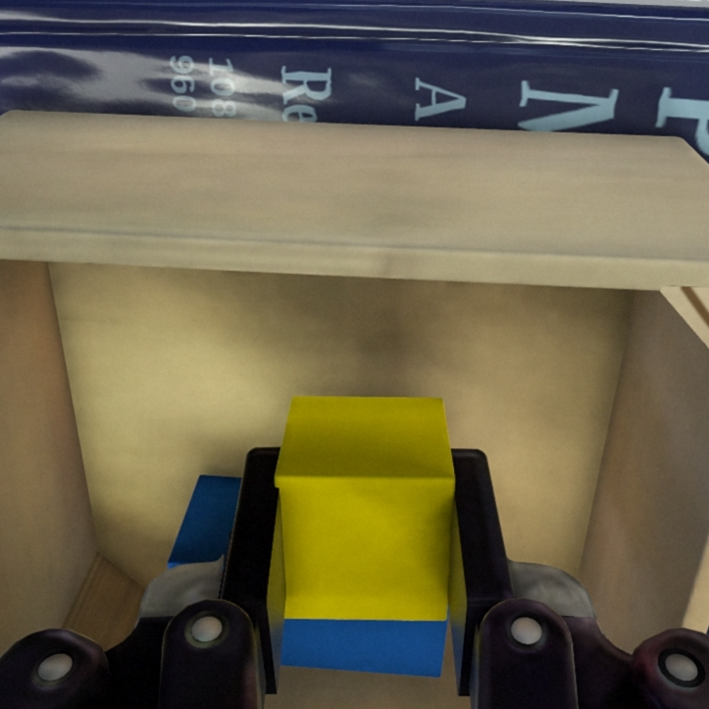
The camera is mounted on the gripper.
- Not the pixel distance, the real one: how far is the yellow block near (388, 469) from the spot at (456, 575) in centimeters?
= 2.0
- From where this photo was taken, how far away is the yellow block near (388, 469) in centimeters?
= 13.9
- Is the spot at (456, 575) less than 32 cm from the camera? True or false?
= true
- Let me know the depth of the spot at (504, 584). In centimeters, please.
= 12.1
